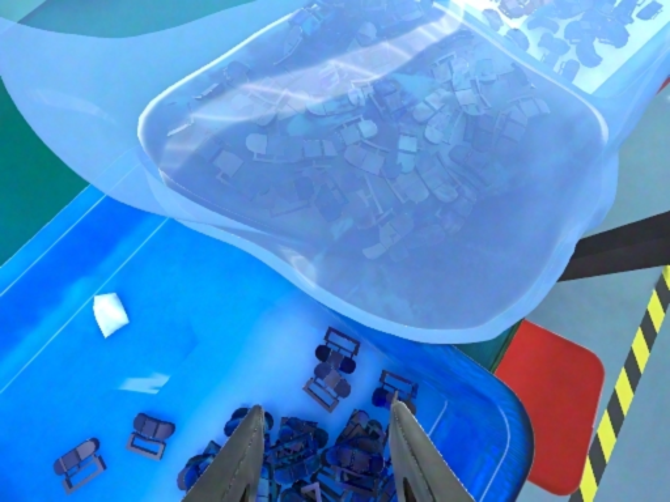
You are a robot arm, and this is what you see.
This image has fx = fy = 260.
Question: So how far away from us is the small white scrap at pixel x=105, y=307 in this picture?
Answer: About 196 mm.

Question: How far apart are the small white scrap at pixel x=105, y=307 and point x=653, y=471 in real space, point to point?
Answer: About 1422 mm.

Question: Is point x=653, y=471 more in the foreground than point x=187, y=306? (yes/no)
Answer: No.

